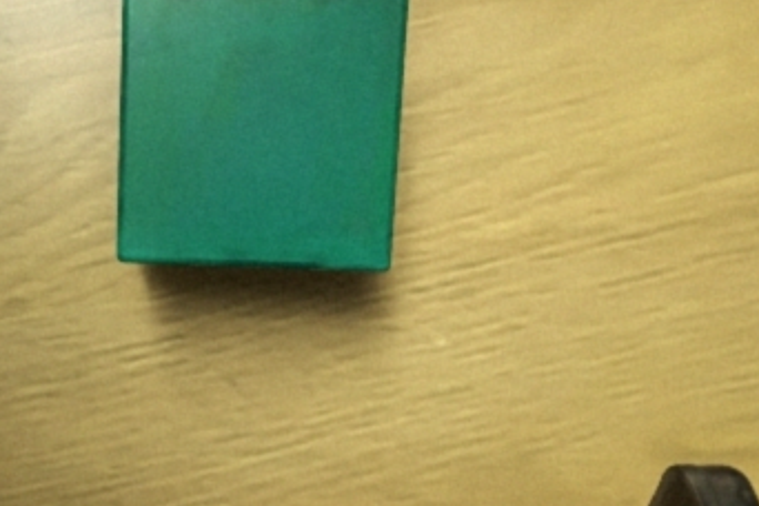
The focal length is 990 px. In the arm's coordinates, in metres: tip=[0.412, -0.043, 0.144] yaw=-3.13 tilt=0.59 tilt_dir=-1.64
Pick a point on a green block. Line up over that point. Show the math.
Green block: at (251, 156)
Spot straight below the gripper: (232, 298)
Gap right in the image ≈ 0.001 m
Gap up in the image ≈ 0.033 m
Image right, in the arm's axes = (cos(yaw), sin(yaw)) = (cos(-3.13), sin(-3.13)) = (-1.000, -0.012)
Image up, in the arm's axes = (-sin(yaw), cos(yaw)) = (0.012, -1.000)
Move = gap right × image right + gap up × image up = 0.001 × (-1.000, -0.012) + 0.033 × (0.012, -1.000) = (-0.001, -0.033) m
New position = tip + move = (0.412, -0.043) + (-0.001, -0.033) = (0.411, -0.076) m
Length of the move = √((-0.001)² + (-0.033)²) = 0.033 m
Lined up already (within 0.02 m)? 0.033 ≥ 0.02, so no
